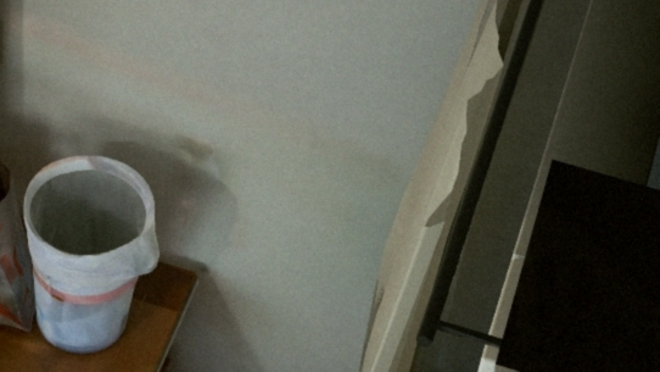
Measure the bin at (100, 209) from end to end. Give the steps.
Real span ≈ 36.7 cm
Opposite edges: (82, 156), (106, 347)
Apparent span = √((106 - 82)² + (347 - 156)²) = 193 px
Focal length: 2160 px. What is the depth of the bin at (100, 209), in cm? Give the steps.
Depth = focal length × real span / apparent span = 2160 × 36.7 / 193 = 410.7 cm
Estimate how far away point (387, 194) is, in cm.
387.3
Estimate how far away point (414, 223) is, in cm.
322.1
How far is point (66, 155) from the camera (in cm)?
406.5
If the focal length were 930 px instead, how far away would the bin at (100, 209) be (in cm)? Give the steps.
Depth = focal length × real span / apparent span = 930 × 36.7 / 193 = 176.8 cm
